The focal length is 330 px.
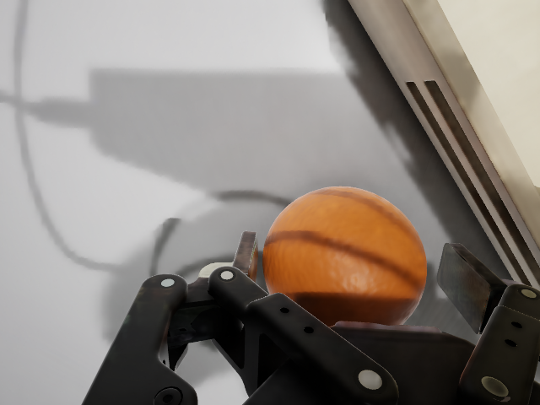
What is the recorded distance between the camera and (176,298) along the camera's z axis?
0.10 meters

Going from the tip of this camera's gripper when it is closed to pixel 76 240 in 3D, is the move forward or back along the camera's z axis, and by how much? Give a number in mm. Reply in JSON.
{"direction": "forward", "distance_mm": 25}

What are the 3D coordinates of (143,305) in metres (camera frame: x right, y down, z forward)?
(-0.036, 0.029, 0.095)

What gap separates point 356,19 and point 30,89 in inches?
6.41

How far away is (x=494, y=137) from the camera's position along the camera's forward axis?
0.382ft

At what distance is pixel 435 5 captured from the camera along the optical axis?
0.342 feet

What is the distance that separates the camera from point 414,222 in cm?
18.5

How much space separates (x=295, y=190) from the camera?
18.1 centimetres

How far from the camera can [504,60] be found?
15.4cm

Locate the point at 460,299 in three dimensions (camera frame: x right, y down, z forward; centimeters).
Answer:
(7.8, 4.0, 13.8)

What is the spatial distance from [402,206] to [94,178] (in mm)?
168

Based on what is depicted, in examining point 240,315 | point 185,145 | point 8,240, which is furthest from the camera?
point 8,240

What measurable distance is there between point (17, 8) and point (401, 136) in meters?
0.19

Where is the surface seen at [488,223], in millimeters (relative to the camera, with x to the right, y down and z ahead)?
(110, 10, 169)

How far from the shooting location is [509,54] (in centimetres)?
15.3

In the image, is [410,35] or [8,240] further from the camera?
[8,240]

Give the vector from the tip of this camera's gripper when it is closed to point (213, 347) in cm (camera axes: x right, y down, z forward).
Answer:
(-7.4, 7.3, 4.6)

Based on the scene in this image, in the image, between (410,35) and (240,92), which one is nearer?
(410,35)

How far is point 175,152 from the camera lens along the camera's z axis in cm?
17.6

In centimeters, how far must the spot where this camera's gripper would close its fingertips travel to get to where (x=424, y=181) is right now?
5.5

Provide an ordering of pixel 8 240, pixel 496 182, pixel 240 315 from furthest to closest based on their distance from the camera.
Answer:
pixel 8 240 → pixel 496 182 → pixel 240 315

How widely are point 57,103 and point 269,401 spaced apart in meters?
0.17

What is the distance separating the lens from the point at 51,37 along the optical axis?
160 mm

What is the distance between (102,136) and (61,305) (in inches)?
4.47

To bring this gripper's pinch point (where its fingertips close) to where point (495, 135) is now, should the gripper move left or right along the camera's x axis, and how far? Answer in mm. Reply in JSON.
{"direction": "right", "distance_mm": 41}

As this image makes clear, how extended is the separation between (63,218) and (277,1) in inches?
6.36
